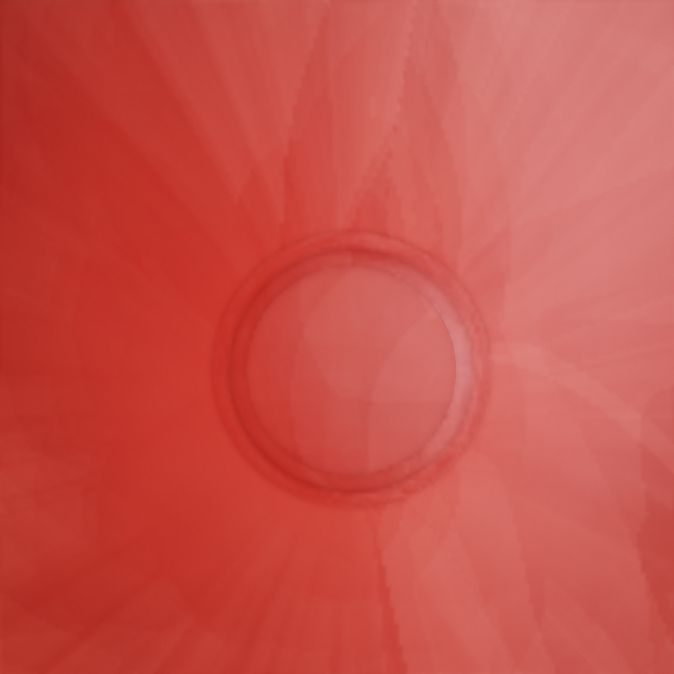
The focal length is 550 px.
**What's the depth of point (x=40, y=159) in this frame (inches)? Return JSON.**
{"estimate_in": 2.4}

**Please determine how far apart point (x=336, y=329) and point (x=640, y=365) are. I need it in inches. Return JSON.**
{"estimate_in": 2.6}

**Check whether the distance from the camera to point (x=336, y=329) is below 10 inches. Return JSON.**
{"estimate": true}

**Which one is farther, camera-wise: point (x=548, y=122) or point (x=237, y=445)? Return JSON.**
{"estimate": "point (x=237, y=445)"}

